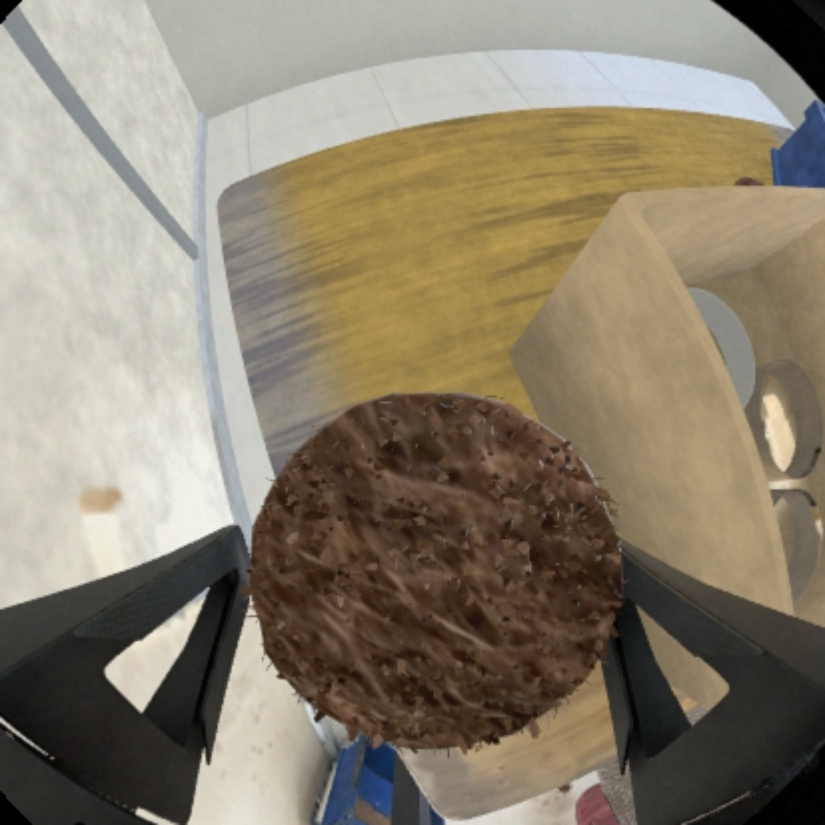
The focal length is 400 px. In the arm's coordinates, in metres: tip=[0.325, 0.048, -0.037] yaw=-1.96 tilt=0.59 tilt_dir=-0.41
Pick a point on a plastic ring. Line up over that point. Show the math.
Plastic ring: pixel (802, 390)
Where the gripper would land: (418, 540)
Error right in the image ≈ 0.289 m
Error up in the image ≈ 0.081 m
Image right, in the arm's axes = (cos(yaw), sin(yaw)) = (cos(-1.96), sin(-1.96)) = (-0.379, -0.925)
Image up, in the arm's axes = (-sin(yaw), cos(yaw)) = (0.925, -0.379)
Move = error right × image right + error up × image up = 0.289 × (-0.379, -0.925) + 0.081 × (0.925, -0.379) = (-0.035, -0.298) m
Goal = tip + move = (0.325, 0.048) + (-0.035, -0.298) = (0.290, -0.250) m
Length of the move = √((-0.035)² + (-0.298)²) = 0.300 m
Lined up to begin with (within 0.02 m)? 0.300 ≥ 0.02, so no
